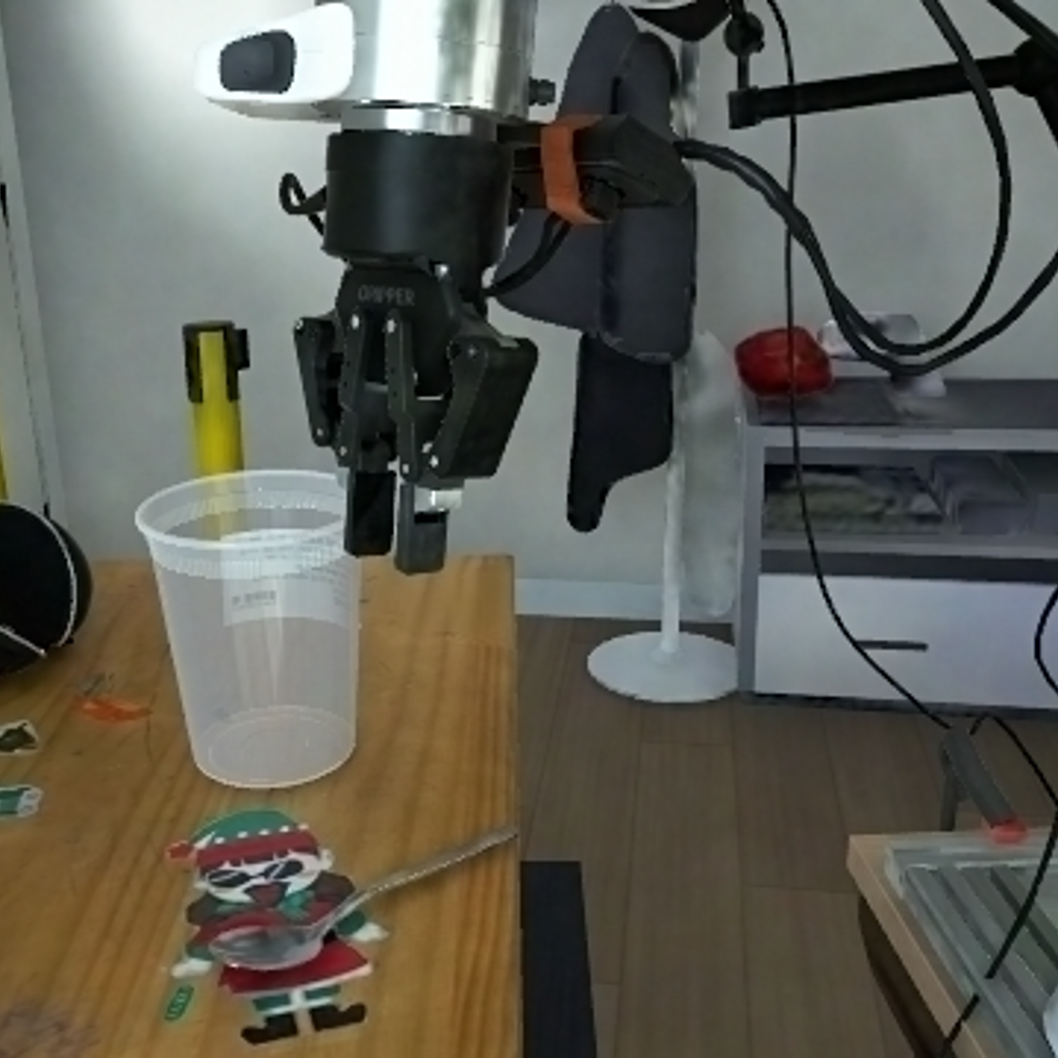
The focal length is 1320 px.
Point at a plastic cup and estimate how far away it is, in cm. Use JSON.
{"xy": [268, 677], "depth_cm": 63.6}
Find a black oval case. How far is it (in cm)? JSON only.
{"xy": [10, 568], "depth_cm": 91.3}
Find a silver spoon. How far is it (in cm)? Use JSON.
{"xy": [254, 953], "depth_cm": 53.2}
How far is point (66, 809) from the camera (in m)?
0.65
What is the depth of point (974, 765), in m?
0.99
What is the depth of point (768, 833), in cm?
229.3
